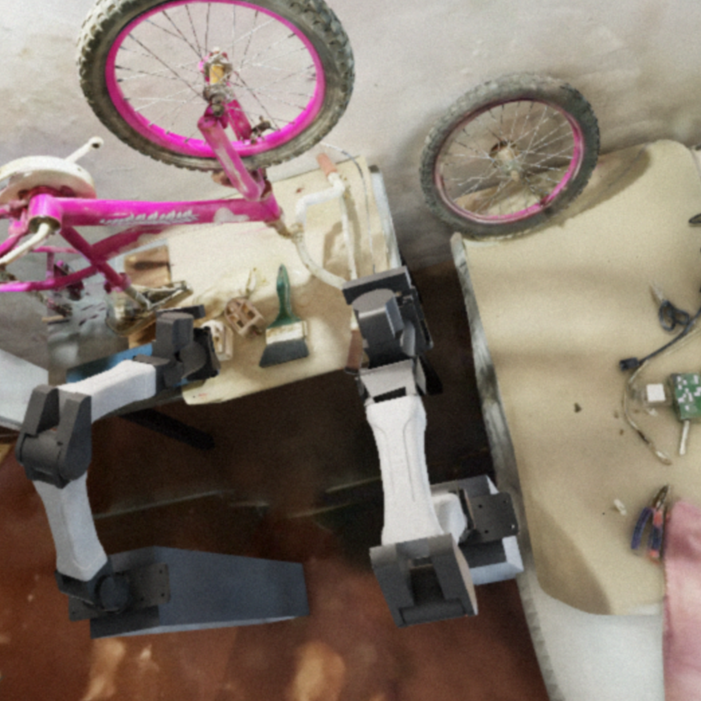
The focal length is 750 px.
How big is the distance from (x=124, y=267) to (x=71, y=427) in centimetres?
73.8

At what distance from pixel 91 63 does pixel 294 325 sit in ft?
2.227

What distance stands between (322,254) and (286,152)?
0.411m

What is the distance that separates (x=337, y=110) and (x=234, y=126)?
205 millimetres

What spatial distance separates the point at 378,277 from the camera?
1028 millimetres

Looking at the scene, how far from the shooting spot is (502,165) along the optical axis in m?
1.650

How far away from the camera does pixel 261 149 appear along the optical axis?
1.219 meters

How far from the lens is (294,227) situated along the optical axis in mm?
1458

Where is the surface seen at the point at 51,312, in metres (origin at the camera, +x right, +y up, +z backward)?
(-0.710, 0.091, -1.767)

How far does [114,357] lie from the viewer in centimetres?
159.6

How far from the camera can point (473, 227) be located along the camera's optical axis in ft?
5.770

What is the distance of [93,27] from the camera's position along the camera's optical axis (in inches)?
38.29

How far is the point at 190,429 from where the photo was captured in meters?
2.166

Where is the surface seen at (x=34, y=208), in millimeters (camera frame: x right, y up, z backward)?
(-538, 241, -1265)

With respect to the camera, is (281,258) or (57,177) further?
(281,258)

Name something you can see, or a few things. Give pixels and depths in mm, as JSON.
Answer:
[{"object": "brownish-pink pedal", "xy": [235, 312], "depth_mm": 1584}, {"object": "bicycle wheel", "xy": [482, 102], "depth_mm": 1540}]

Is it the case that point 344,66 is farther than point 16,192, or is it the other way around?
point 16,192
